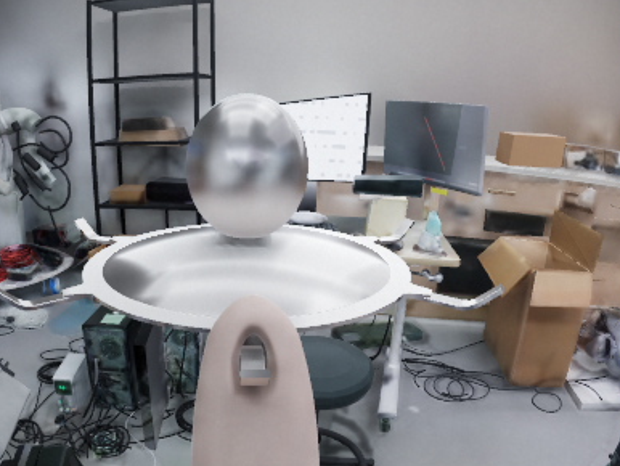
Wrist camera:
Question: Check whether the distance from the camera to the black stool near 349,381 is below 300 cm.
A) No B) Yes
Answer: B

Question: Please tell me the depth of the steel utensil stand near 163,288 as seen from the camera.
A) 16 cm B) 10 cm C) 26 cm D) 7 cm
Answer: B

Question: Report the depth value at the spot at 540,450.
A) 231 cm B) 354 cm C) 99 cm D) 151 cm
Answer: D

